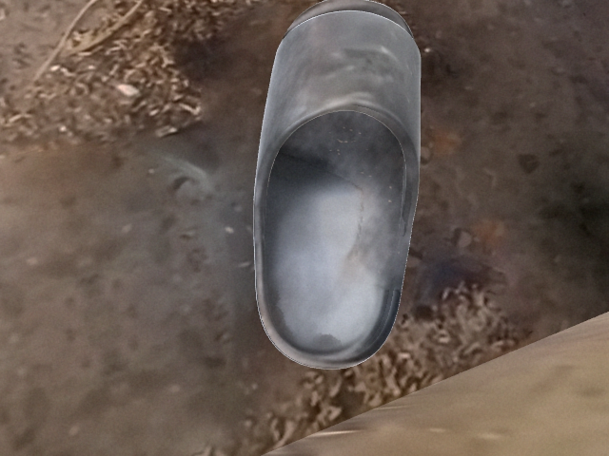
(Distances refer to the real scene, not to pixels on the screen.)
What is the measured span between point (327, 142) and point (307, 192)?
4.3cm

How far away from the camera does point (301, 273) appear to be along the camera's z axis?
0.759 feet

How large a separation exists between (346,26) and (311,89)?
5.1 cm

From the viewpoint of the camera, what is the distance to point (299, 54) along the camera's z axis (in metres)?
0.221

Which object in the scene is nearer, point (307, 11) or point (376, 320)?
point (376, 320)

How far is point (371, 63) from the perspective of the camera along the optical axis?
8.04 inches

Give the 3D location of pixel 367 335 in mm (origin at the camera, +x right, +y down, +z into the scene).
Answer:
(40, 68, 227)

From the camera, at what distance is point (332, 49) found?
8.21 inches

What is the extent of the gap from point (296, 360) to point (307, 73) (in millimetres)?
170

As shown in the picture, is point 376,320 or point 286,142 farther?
point 286,142

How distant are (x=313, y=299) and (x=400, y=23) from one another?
21.3 centimetres

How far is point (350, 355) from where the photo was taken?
0.721 ft

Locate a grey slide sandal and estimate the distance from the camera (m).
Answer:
[330,272], 0.233 m

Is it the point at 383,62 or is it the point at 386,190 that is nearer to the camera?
the point at 383,62

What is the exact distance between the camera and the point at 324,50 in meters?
0.211

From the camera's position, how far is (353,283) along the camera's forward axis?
232mm

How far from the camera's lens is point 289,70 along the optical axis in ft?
0.725

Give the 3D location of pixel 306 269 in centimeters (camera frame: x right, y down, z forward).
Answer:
(0.2, 2.7, 23.2)
